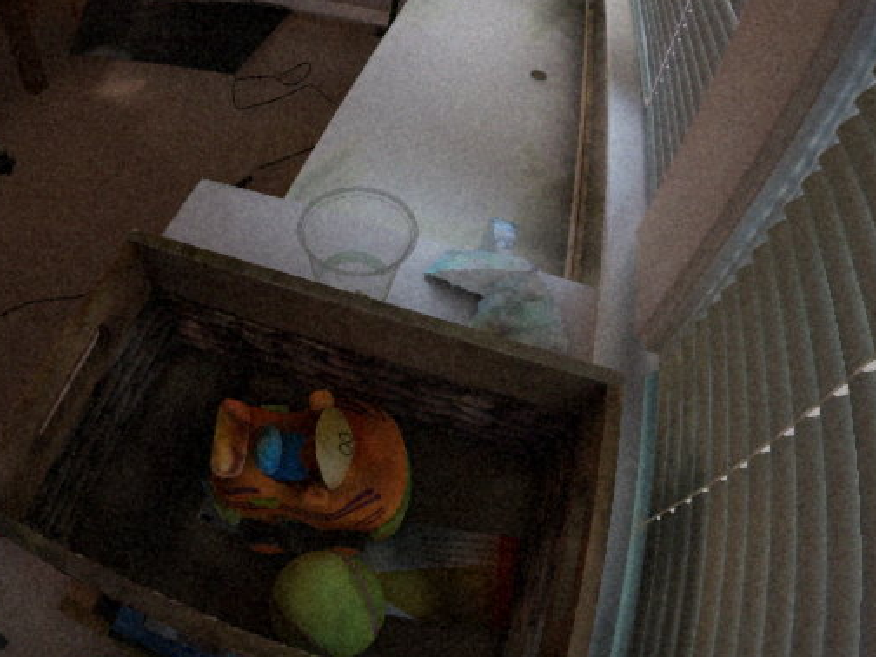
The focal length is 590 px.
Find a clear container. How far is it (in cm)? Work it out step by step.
Position in the image: (360, 237)
Endpoints: (299, 221), (409, 254)
Apparent span = sqrt((409 - 299)^2 + (254 - 221)^2) = 115 px
Real span ≈ 8.9 cm
Depth = focal length * real span / apparent span = 590 * 8.9 / 115 = 45.7 cm
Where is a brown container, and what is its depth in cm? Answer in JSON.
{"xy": [508, 449], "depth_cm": 38.8}
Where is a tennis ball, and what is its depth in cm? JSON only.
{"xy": [311, 609], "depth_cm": 26.6}
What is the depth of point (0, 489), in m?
0.252
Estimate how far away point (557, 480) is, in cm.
33.7
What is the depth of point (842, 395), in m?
0.187
